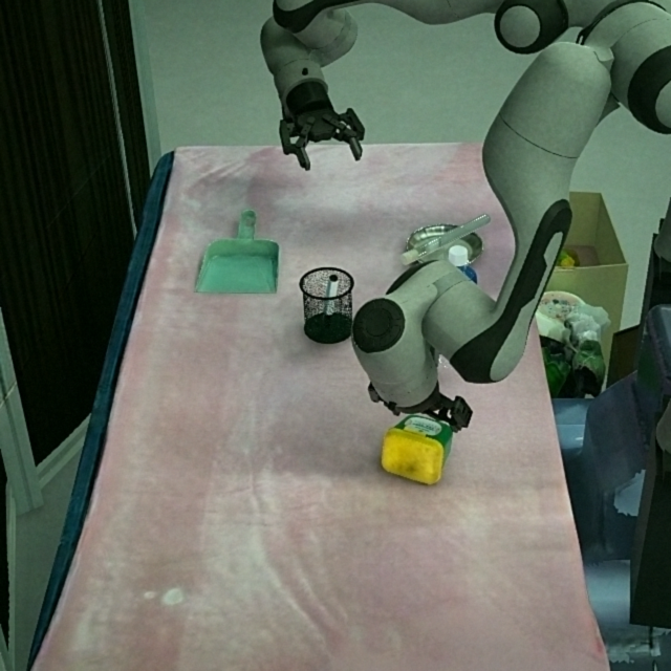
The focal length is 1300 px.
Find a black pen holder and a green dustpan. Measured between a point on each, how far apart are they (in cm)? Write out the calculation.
Black pen holder: pixel (344, 323), depth ≈ 217.9 cm
Green dustpan: pixel (240, 262), depth ≈ 232.9 cm
Difference across the image ≈ 21.5 cm
Depth difference = 232.9 - 217.9 = 15.0 cm
Straight-line distance = sqrt(difference across the image^2 + depth difference^2) = sqrt(21.5^2 + 15.0^2) = 26.2 cm
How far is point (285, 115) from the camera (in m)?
2.370
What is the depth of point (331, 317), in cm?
214.6
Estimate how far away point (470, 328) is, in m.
1.600
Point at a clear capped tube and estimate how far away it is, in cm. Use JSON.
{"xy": [482, 218], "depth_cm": 236.6}
